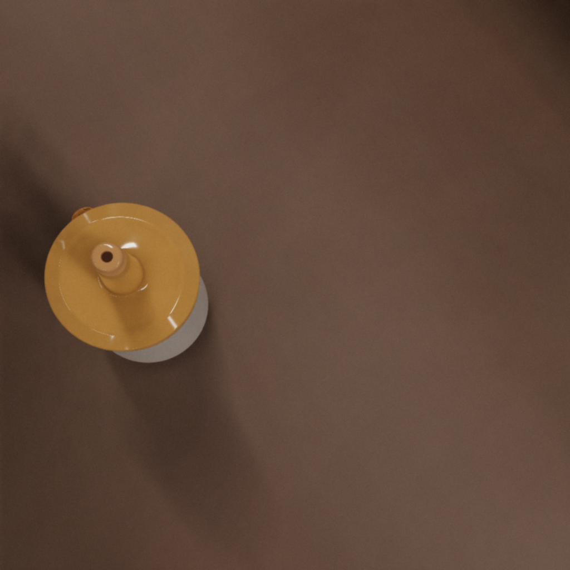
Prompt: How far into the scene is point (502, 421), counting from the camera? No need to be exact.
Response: 37 centimetres

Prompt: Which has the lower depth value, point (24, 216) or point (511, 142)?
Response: point (24, 216)

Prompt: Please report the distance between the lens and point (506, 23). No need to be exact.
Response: 41 centimetres

